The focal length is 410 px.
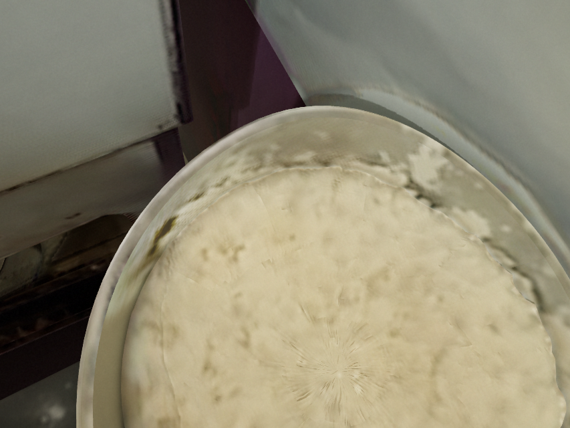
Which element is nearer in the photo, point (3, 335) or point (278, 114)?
point (278, 114)

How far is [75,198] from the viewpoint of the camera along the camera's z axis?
0.335m

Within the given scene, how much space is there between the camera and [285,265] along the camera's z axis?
0.166 meters

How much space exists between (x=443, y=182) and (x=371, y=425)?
0.320ft

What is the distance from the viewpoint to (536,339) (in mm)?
158

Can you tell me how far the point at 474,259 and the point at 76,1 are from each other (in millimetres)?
188

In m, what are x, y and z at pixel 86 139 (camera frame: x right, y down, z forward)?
(-0.119, -0.045, 0.243)

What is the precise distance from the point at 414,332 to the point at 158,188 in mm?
307

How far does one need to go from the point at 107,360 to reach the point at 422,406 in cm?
11.2

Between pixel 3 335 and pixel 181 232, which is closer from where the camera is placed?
pixel 181 232

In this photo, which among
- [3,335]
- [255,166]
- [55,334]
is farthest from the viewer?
[55,334]

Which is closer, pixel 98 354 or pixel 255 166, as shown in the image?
pixel 98 354

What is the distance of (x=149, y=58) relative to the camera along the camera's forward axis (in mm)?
205

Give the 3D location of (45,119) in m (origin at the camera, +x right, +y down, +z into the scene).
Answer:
(-0.123, -0.049, 0.209)

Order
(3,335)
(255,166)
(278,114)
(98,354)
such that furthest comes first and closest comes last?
1. (3,335)
2. (255,166)
3. (278,114)
4. (98,354)

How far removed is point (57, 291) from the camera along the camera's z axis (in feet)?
1.595

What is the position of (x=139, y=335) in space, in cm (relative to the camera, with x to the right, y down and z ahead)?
(-5.5, 4.6, 15.5)

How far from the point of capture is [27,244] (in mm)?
371

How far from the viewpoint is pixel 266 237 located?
0.170m

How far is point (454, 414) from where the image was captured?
14.8 cm

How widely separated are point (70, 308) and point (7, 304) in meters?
0.064

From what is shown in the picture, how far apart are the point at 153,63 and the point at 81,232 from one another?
50.4 centimetres

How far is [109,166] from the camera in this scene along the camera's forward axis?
0.315 metres
